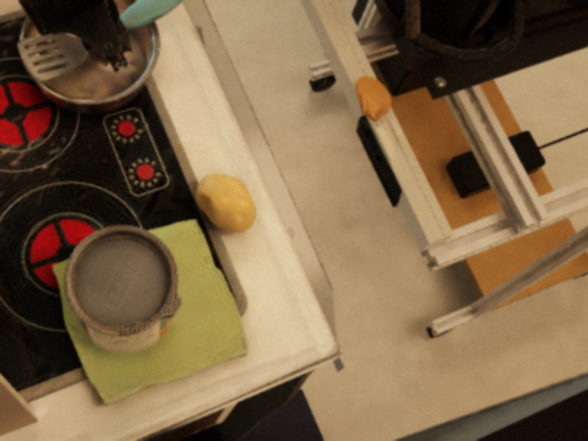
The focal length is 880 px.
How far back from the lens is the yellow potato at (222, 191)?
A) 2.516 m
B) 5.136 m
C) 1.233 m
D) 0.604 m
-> D) 0.604 m
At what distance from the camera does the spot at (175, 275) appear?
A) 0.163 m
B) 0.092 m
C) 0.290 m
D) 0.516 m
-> D) 0.516 m
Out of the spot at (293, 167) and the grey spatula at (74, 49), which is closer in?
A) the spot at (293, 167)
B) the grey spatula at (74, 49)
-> B) the grey spatula at (74, 49)
